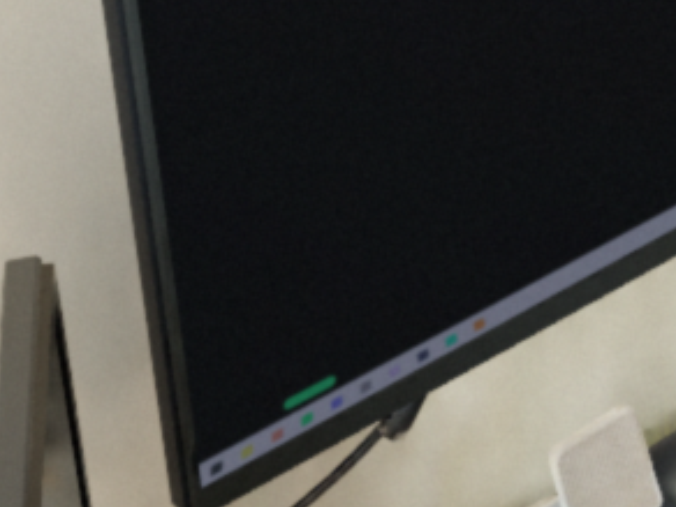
### Give me the range from the camera to point x=38, y=420. Give it in meters. Roughly is fine. Leave out the unit.
1.8

### Which one is deeper in the image, point x=5, y=498 or point x=596, y=482?
point x=596, y=482

### Is point x=165, y=362 nearer to the point the photo was taken from than point x=31, y=371? Return a boolean.
false

### I'm wondering how far point x=5, y=498 is from point x=165, y=362. Give it in meters. Roughly is fine. Leave out the unit.
0.4

### How far is point x=31, y=371 located from point x=167, y=431 (meters)? Roughly is fine. Leave out the unit.
0.3

